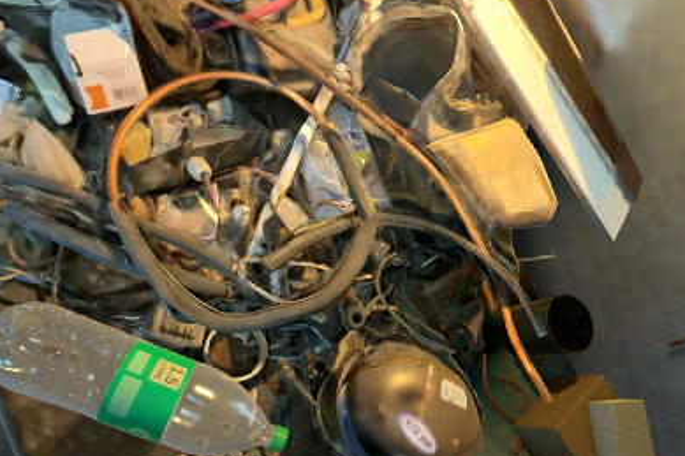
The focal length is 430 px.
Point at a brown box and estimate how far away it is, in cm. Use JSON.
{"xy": [560, 453], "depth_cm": 68.8}
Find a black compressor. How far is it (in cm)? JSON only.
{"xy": [393, 400], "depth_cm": 47.6}
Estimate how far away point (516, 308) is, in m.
0.769
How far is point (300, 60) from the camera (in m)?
0.570
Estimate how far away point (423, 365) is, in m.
0.510
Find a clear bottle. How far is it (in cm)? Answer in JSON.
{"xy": [136, 384], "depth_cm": 47.2}
